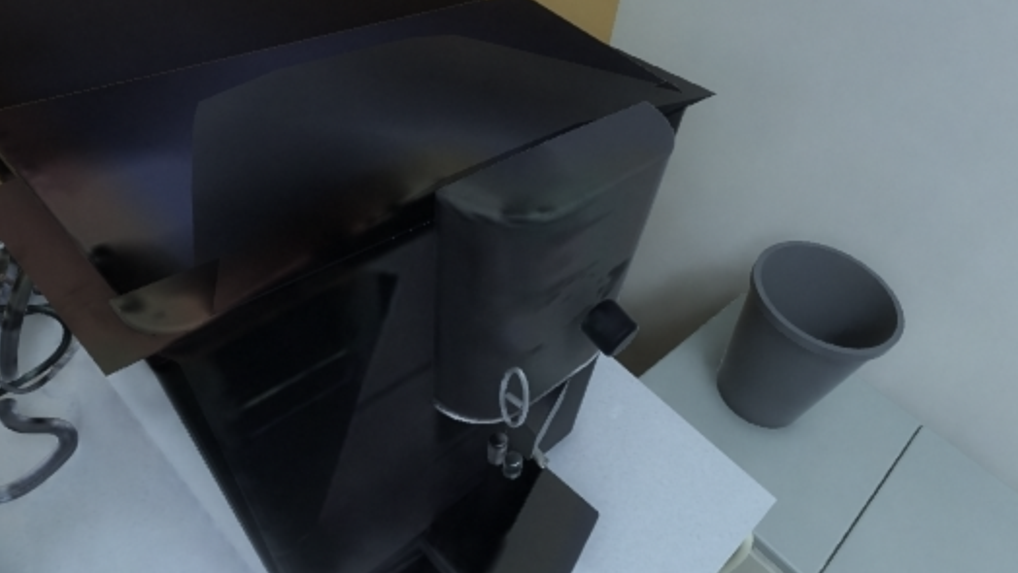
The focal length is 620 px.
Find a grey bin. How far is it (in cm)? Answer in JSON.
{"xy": [774, 364], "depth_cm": 75.2}
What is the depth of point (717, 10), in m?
0.846
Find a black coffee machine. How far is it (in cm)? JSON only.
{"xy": [436, 313], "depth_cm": 27.2}
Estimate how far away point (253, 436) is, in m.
0.238
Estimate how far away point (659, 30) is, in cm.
92.0
